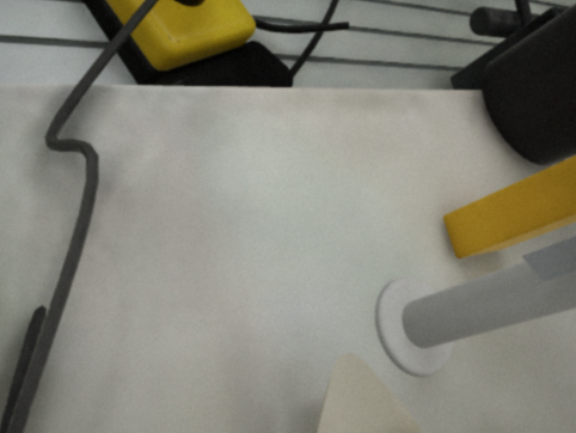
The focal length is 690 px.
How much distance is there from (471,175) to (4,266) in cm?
27.4

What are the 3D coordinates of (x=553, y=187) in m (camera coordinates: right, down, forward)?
(0.126, -0.014, 0.326)

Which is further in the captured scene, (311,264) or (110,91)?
(311,264)

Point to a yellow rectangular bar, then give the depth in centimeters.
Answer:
(545, 203), 33.0 centimeters

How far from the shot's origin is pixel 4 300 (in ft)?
0.773

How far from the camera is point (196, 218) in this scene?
291mm

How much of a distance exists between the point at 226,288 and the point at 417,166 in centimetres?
15.1

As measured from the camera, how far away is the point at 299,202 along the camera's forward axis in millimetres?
327

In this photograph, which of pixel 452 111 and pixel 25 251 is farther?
pixel 452 111

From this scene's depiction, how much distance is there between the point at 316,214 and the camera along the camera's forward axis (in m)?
0.330

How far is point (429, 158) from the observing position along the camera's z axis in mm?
395

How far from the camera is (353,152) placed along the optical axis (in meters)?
0.360

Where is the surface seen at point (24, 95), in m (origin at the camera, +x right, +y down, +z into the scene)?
(-0.102, -0.047, 0.266)

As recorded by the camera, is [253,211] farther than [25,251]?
Yes

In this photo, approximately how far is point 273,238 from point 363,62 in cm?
26.9

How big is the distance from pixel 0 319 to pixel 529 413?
0.274 meters

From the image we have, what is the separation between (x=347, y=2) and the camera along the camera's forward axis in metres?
0.550

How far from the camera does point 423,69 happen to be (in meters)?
0.575
